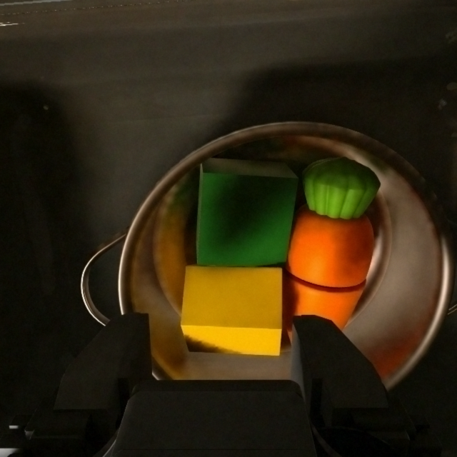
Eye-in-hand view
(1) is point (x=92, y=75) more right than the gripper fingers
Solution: No
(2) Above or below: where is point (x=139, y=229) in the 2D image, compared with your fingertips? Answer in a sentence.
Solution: Point (x=139, y=229) appears above the fingertips in the 2D image.
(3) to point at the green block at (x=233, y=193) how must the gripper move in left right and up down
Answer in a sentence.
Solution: It needs 0.004 m to the right and 0.041 m up.
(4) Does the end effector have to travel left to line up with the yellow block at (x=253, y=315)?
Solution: No
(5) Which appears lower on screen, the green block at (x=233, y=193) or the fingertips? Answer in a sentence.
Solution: In the picture, the fingertips appear lower than the green block at (x=233, y=193).
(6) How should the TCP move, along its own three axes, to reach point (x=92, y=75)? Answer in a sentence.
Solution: The TCP reaches point (x=92, y=75) after a tool-frame translation of 0.048 m to the left, 0.083 m up and 0.049 m forward.
